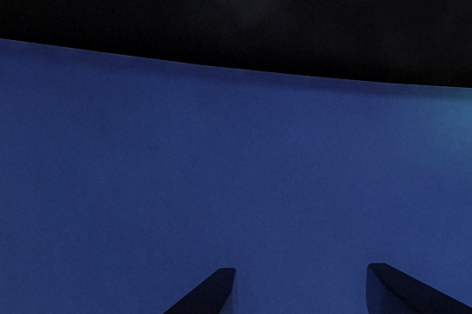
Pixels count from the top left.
gripper line-up move for the surface at <189, 16> = 3.0 centimeters left and 6.3 centimeters up
TCP lateral offset to the surface at <246, 22> = 1.3 centimeters left
in-hand camera vertical offset from the tool axis to the surface at <246, 22> = 6.2 centimeters up
range to the surface at <115, 17> from gripper tips = 9.2 centimeters
end effector to the surface at <246, 22> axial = 4.4 centimeters
